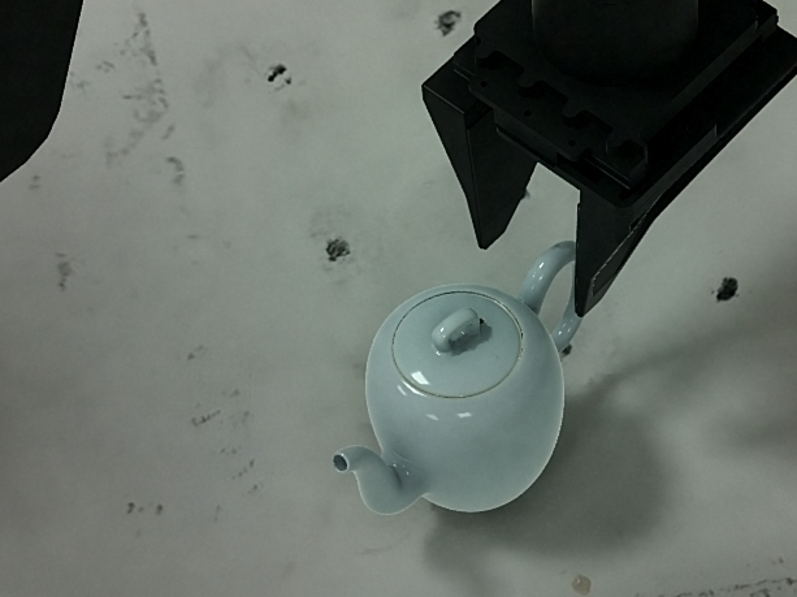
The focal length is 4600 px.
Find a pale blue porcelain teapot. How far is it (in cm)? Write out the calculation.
Pixel: (416, 459)
Endpoints: (373, 340), (562, 407)
Apparent size = √((562 − 373)² + (407 − 340)²) = 201 px
Real size ≈ 7.2 cm
Depth = focal length × real size ÷ apparent size = 4600 × 7.2 ÷ 201 = 164.8 cm
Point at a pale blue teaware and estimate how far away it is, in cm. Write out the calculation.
Pixel: (451, 344)
Endpoints: (392, 345), (522, 345)
Apparent size = 522 − 392 = 130 px
Real size ≈ 4.6 cm
Depth = focal length × real size ÷ apparent size = 4600 × 4.6 ÷ 130 = 162.8 cm
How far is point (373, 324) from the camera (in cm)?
173.0
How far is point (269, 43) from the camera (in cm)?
181.0
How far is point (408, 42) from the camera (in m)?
1.81
